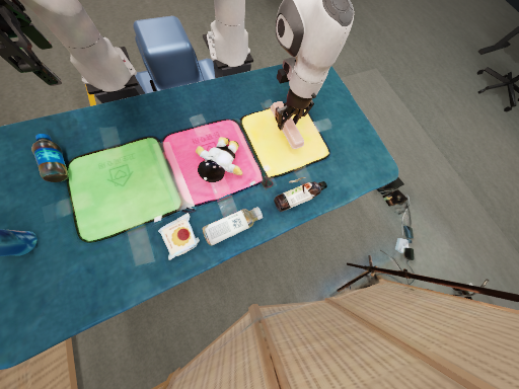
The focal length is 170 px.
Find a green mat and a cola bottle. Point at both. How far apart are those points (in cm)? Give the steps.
Green mat: pixel (100, 201), depth ≈ 53.6 cm
Cola bottle: pixel (54, 162), depth ≈ 51.0 cm
Offset across the image ≈ 16.3 cm
Depth offset = 53.6 - 51.0 = 2.6 cm
Straight-line distance = √(offset across the image² + depth offset²) = √(16.3² + 2.6²) = 16.5 cm
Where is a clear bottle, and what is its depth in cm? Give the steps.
Location: (211, 232)
Edge pixels: (204, 237), (255, 213)
Apparent size = √((255 - 204)² + (237 - 213)²) = 56 px
Real size ≈ 16.5 cm
Depth = focal length × real size / apparent size = 170 × 16.5 / 56 = 50.1 cm
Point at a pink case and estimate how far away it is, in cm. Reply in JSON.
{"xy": [295, 141], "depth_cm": 60.6}
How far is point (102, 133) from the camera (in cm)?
60.3
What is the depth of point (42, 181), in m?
0.534
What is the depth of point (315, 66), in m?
0.391
